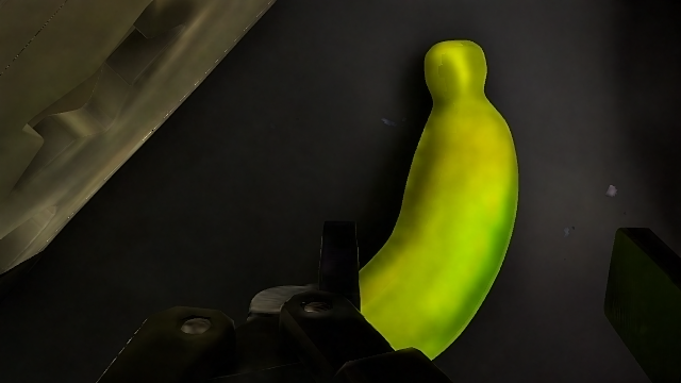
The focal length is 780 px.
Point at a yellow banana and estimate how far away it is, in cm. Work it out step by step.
Position in the image: (478, 215)
Edges: (405, 186), (514, 220)
Size in pixels = sqrt((514 - 405)**2 + (220 - 186)**2) = 114 px
Physical size ~ 2.7 cm
Distance from the camera = focal length * physical size / size in pixels = 780 * 2.7 / 114 = 18.5 cm
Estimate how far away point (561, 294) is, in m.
0.211
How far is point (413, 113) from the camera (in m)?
0.205
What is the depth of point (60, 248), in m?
0.205
